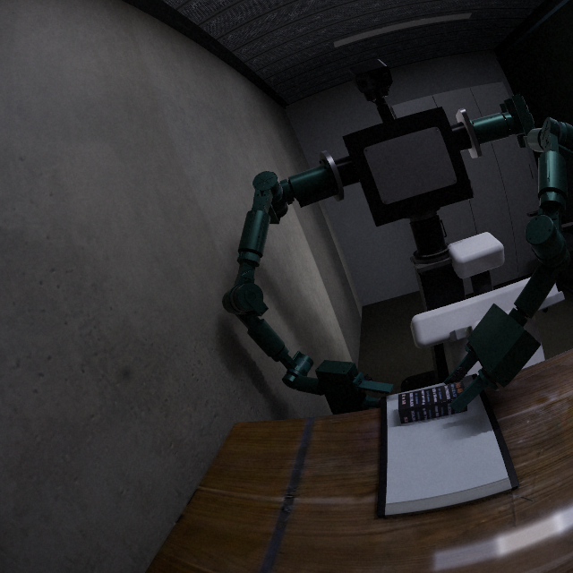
I want to know how far the black box at (421, 399) is from the camera. Answer in meters. Tell me briefly.

Around 0.439 m.

Which is nearer in depth, the spot at pixel (387, 517) or the spot at pixel (115, 259)? Tell me briefly.

the spot at pixel (387, 517)

In this picture, how far from the camera is the rectangular panel at (474, 472)? Answer in meters. Tell me briefly.

Maybe 0.284 m.

depth of the spot at pixel (24, 183)
Answer in meters. Tell me briefly.

Close to 0.306 m.

Estimate depth: the spot at pixel (345, 391). Answer in meters. Answer in a sentence.

I'd estimate 0.596 m.

what is distance between the rectangular panel at (474, 472) and the spot at pixel (115, 259)
Answer in meters. Tell me briefly.

0.730 m or so.

